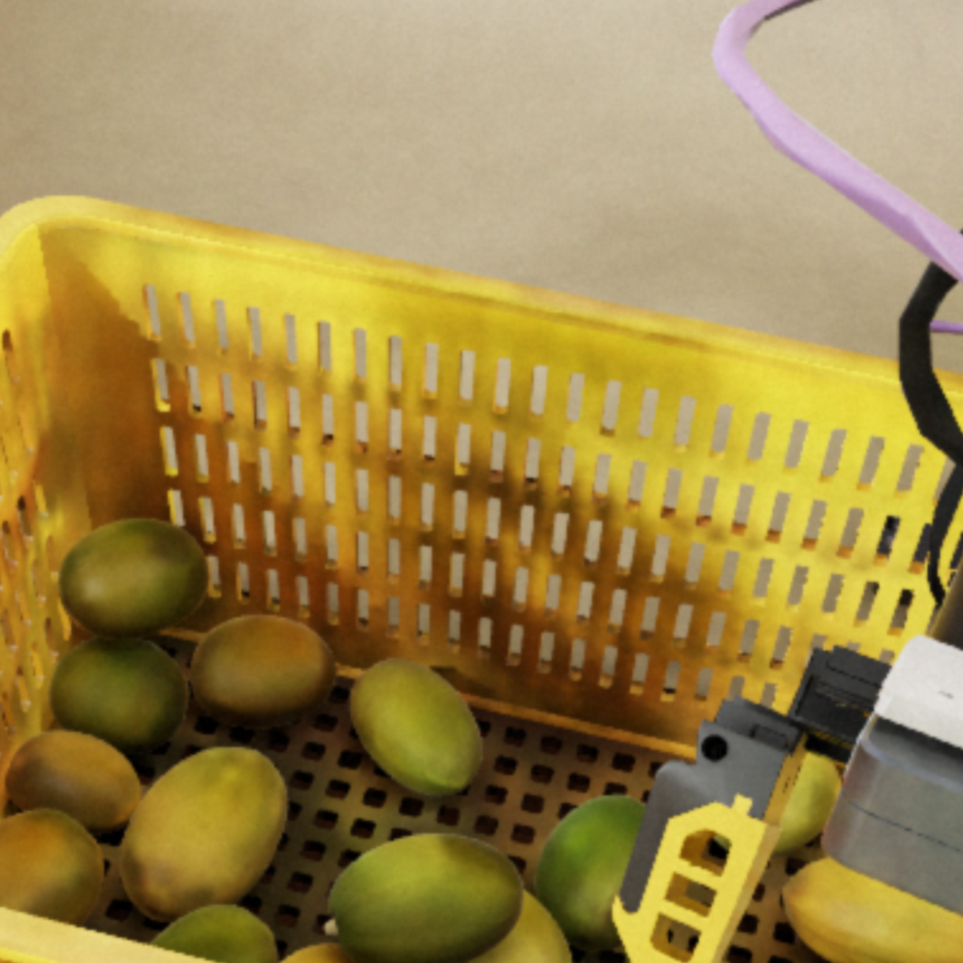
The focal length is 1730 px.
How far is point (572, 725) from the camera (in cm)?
87.8
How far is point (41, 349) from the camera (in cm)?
75.0
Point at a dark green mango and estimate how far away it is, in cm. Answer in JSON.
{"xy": [374, 913], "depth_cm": 69.4}
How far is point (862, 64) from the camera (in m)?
1.318
